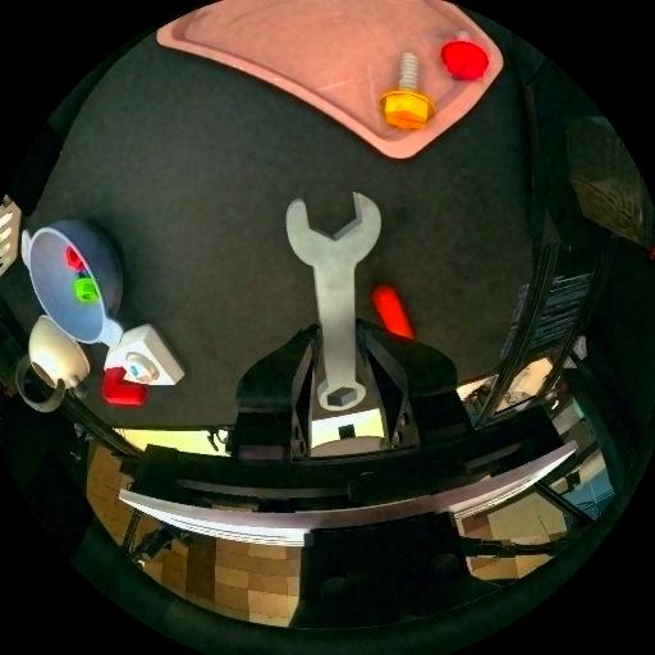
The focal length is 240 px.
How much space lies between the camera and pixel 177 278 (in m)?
0.181

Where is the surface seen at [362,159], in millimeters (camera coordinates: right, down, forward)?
(24, -115, 135)

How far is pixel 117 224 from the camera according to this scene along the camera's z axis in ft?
0.456

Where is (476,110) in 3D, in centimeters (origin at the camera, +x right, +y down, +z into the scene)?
(11.2, -16.3, 10.2)

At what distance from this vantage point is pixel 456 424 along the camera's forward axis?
6.4cm

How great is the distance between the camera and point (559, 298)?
8.61 inches

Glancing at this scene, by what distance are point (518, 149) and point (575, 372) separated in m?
0.454

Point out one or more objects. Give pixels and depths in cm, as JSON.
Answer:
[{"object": "white kettle", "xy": [72, 361], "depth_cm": 19.1}, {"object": "yellow toy bolt", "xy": [415, 110], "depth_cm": 8.8}, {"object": "toy wrench", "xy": [329, 279], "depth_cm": 11.7}, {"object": "blue pot", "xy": [59, 287], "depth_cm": 13.6}]

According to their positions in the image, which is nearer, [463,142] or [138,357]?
[463,142]

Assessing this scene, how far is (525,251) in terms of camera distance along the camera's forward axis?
178mm

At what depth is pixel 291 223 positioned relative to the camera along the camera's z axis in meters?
0.097

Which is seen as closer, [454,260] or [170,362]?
[454,260]

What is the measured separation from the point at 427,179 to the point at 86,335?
13.19 inches

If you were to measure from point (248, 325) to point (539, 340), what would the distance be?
403mm

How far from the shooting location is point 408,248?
0.180 metres

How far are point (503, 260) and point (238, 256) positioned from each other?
24.3 centimetres

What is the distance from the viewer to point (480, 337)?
249mm

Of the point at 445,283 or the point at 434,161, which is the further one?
the point at 445,283
